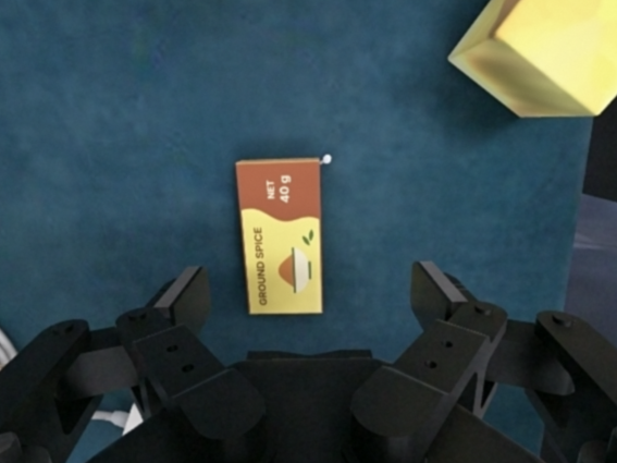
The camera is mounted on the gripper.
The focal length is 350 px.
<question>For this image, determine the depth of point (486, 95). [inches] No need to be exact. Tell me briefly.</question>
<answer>In this image, the depth of point (486, 95) is roughly 10 inches.</answer>
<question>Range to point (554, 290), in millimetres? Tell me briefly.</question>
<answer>The depth of point (554, 290) is 293 millimetres.</answer>
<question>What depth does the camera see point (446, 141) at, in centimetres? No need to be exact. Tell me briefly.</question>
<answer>The distance from the camera to point (446, 141) is 26 centimetres.</answer>
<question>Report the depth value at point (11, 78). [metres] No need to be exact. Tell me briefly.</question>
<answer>The depth of point (11, 78) is 0.25 metres.</answer>
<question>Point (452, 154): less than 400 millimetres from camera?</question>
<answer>yes</answer>
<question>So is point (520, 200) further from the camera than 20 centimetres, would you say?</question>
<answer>yes</answer>
